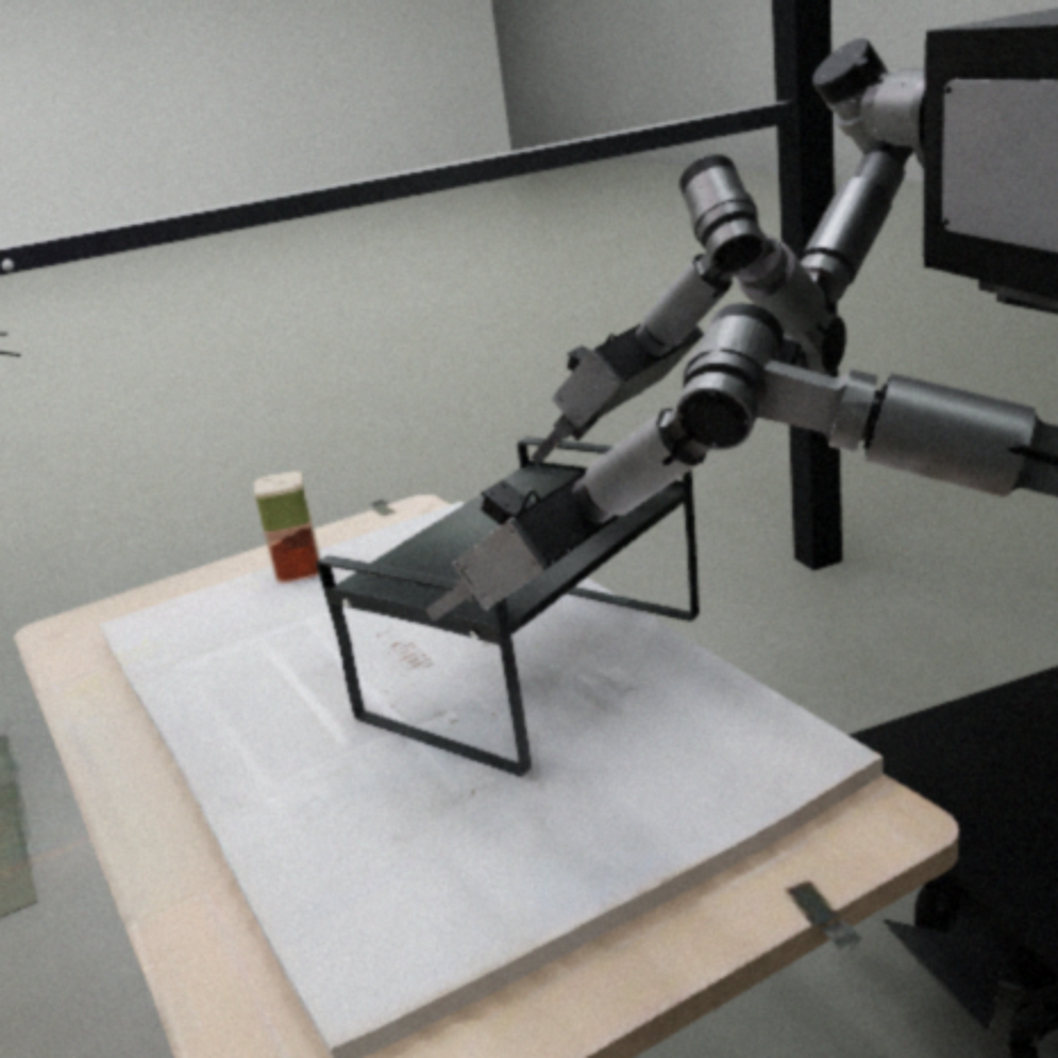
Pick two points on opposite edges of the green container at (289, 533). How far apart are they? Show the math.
Actual size ≈ 13.6 cm
Endpoints: (276, 475), (300, 580)
Apparent size = sqrt((300 - 276)^2 + (580 - 475)^2) = 108 px
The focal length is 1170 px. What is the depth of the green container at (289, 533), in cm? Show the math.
Depth = focal length * actual size / apparent size = 1170 * 13.6 / 108 = 147.3 cm
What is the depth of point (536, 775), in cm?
103.6
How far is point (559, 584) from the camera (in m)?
1.037
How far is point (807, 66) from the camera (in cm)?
225.3
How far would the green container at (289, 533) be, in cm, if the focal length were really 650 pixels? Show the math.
Depth = focal length * actual size / apparent size = 650 * 13.6 / 108 = 81.9 cm
